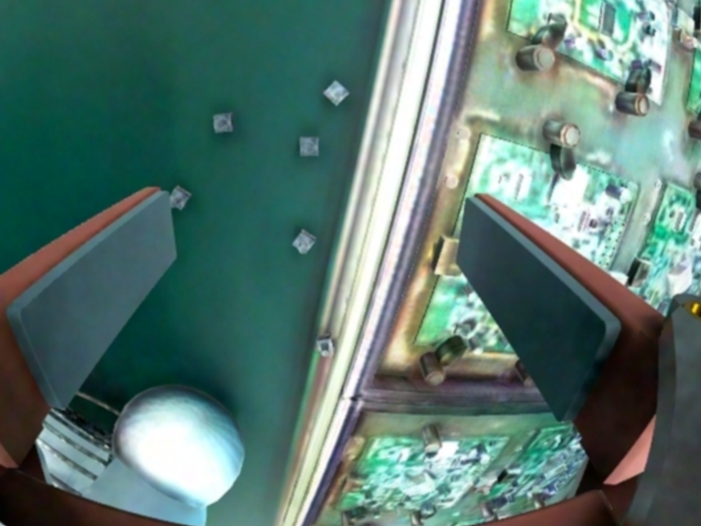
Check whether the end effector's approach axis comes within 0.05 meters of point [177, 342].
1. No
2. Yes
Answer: 1
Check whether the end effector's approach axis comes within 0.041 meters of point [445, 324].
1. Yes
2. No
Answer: 2
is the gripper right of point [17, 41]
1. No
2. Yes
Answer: 2
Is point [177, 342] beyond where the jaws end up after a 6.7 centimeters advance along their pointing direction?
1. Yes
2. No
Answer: 2
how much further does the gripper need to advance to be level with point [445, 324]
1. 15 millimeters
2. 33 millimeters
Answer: 2
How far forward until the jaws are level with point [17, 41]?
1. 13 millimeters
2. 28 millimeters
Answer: 2
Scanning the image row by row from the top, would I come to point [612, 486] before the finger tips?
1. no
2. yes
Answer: 1
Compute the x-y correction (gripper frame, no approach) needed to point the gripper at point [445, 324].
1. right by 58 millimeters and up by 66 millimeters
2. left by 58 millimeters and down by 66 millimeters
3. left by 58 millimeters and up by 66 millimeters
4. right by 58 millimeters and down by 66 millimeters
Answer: 4
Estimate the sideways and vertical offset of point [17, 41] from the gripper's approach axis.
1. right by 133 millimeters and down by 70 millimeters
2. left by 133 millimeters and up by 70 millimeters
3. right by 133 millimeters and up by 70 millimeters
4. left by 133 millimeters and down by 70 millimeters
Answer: 2
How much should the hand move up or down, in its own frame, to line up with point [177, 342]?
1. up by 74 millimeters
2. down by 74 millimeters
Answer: 2
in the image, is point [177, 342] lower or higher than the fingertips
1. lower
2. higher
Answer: 1
